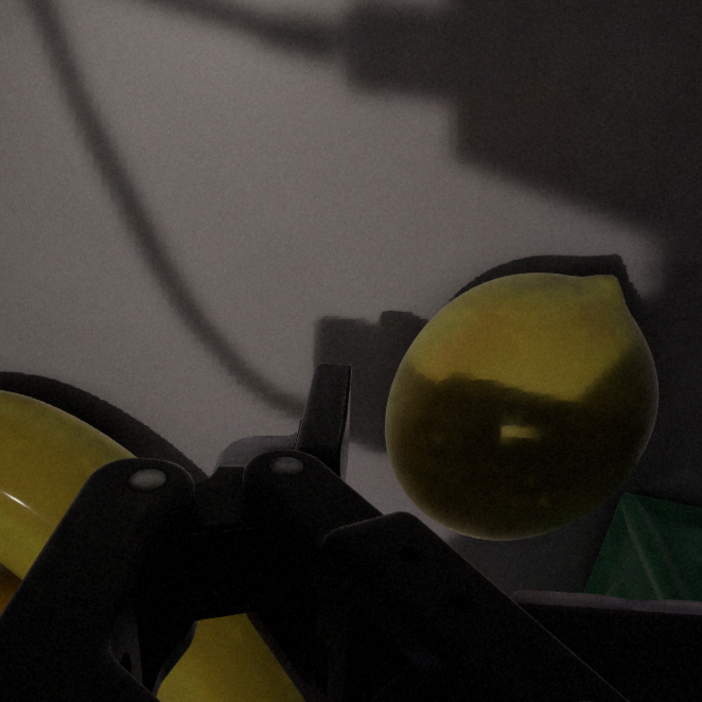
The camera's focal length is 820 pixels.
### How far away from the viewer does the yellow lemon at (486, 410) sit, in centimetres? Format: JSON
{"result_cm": 15.0}

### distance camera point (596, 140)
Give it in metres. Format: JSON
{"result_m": 0.180}

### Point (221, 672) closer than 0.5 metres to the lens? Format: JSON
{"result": true}

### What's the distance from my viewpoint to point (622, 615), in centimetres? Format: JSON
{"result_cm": 9.3}

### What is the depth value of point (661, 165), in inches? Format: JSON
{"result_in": 7.1}

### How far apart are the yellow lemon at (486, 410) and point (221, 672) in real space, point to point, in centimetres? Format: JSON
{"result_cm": 10.0}

